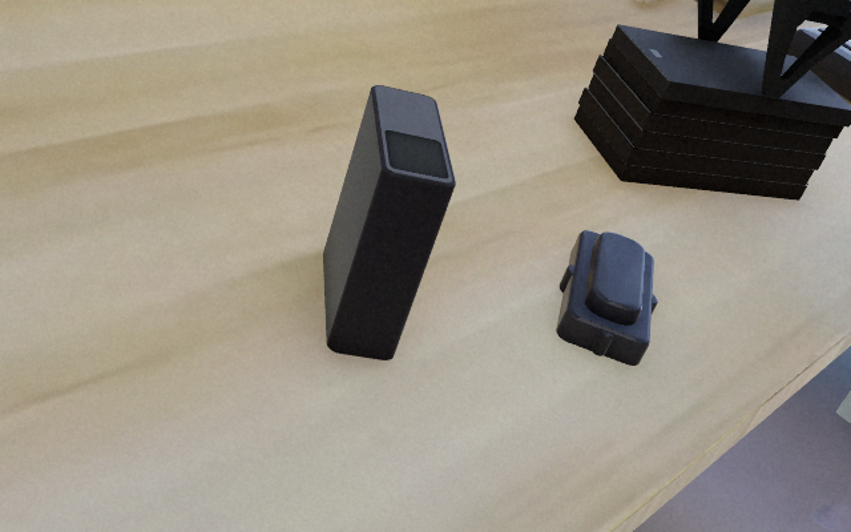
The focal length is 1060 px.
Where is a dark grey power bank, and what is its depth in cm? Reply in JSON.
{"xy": [418, 177], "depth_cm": 45.7}
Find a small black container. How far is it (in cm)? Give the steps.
Position in the image: (603, 309)
Endpoints: (561, 280), (653, 308)
Apparent size = √((653 − 561)² + (308 − 280)²) = 96 px
Physical size ≈ 5.5 cm
Distance from the camera = focal length × physical size / apparent size = 1060 × 5.5 / 96 = 60.7 cm
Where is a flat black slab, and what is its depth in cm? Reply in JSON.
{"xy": [708, 64], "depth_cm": 75.7}
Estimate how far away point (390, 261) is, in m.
0.479
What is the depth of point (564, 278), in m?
0.610
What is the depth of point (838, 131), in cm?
78.5
